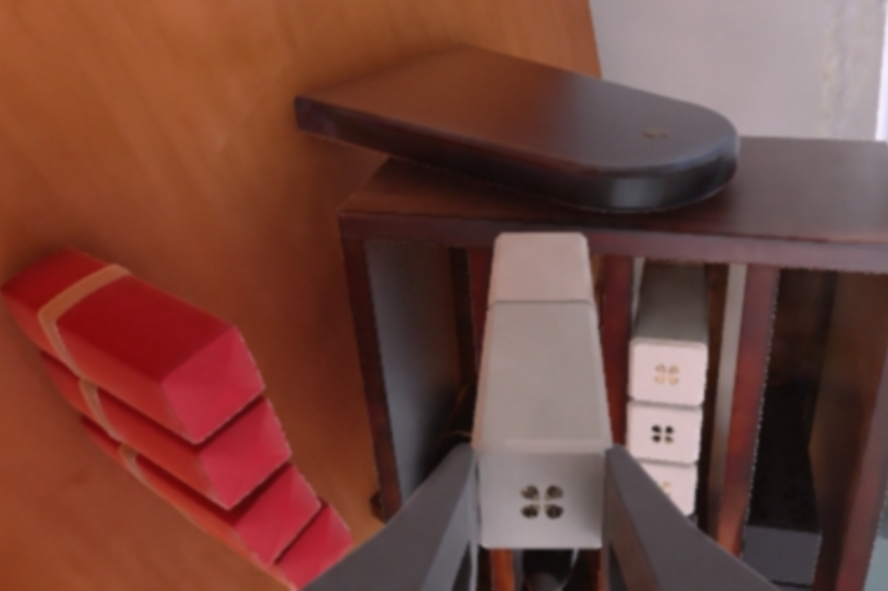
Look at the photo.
Input: How far is the square red lipstick located at column 49, row 300 displaced sideways from the gripper fingers in centimetres? Round it.
Output: Left: 12 centimeters.
Input: What planar nudge makes the fingers point straight at the square white lipstick located at column 541, row 256 in centimetres? Round it.
Output: Right: 0 centimeters, up: 1 centimeter.
Input: How far away along the pointing direction is the square white lipstick located at column 541, row 256 from the gripper fingertips in centimetres? Round it.
Output: 6 centimeters.
